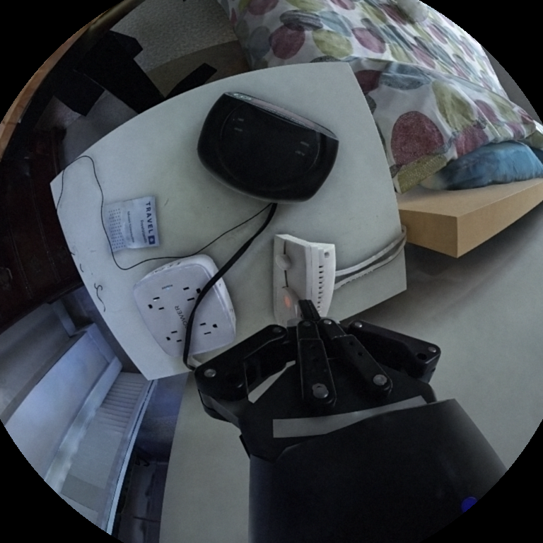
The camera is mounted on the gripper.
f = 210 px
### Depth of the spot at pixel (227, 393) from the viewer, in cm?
7.3

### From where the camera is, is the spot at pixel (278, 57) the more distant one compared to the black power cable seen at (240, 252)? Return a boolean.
True

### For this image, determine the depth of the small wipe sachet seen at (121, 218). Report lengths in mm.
206

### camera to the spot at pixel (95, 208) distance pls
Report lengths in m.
0.199

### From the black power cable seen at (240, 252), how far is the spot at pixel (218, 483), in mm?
257

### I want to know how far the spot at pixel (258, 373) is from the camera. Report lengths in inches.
4.0

